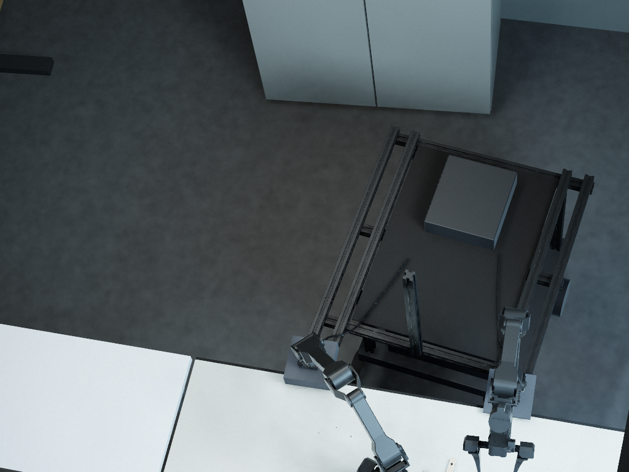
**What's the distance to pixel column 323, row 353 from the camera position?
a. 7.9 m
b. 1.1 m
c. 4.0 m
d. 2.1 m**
c

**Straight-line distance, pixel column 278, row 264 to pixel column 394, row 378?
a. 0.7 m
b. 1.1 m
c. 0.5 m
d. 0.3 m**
a

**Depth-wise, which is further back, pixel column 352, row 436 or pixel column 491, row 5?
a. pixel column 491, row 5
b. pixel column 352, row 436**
a

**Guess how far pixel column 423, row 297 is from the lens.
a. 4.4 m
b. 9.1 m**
a

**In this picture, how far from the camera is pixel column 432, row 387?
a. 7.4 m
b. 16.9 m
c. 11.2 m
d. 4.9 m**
d

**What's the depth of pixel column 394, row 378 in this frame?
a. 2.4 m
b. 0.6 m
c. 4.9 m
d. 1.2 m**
c

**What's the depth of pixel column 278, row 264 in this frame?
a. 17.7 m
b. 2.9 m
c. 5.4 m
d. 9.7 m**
c

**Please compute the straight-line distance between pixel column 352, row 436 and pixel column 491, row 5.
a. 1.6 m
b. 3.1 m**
a

